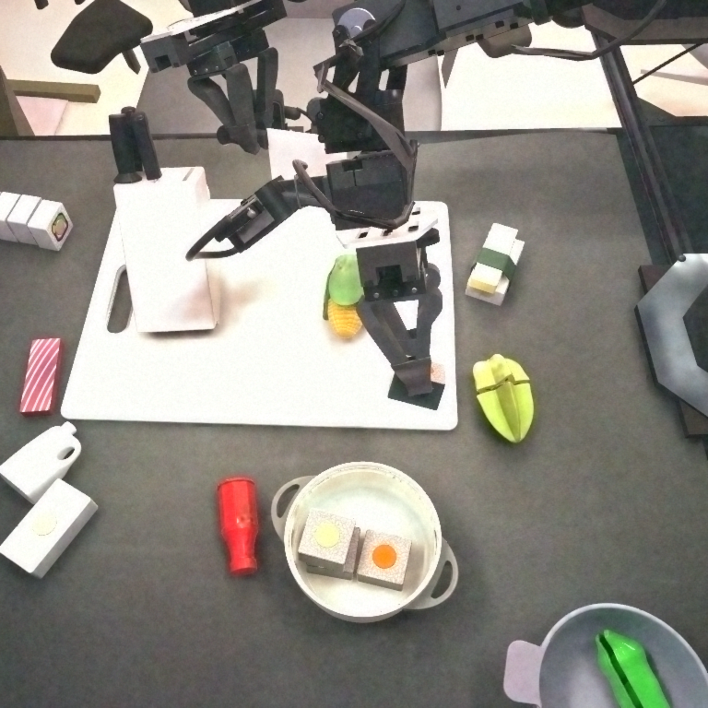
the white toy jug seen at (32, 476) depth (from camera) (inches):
23
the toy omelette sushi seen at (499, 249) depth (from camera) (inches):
27
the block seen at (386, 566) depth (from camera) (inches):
21
